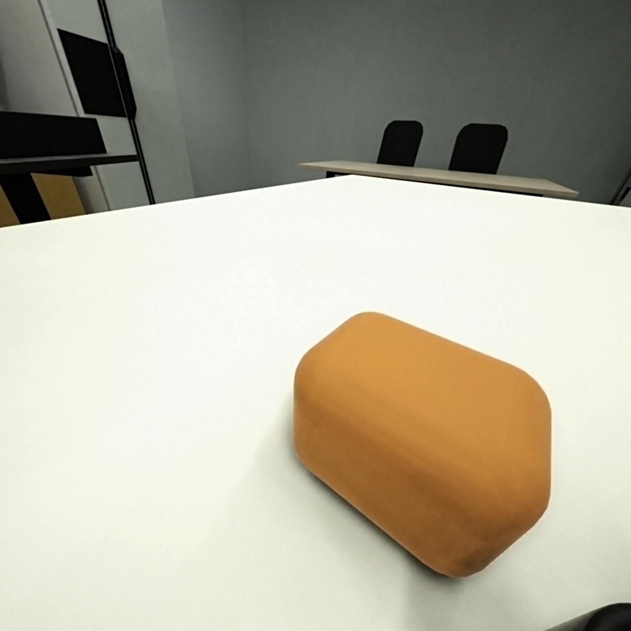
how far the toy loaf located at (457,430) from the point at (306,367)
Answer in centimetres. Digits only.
3.5

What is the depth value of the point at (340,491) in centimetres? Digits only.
7.5

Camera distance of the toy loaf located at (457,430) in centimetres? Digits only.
5.2

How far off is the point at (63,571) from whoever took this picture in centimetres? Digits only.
6.7

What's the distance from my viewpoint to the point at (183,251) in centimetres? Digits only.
24.9

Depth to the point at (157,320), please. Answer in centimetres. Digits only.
15.6

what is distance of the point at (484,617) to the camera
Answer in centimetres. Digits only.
6.4

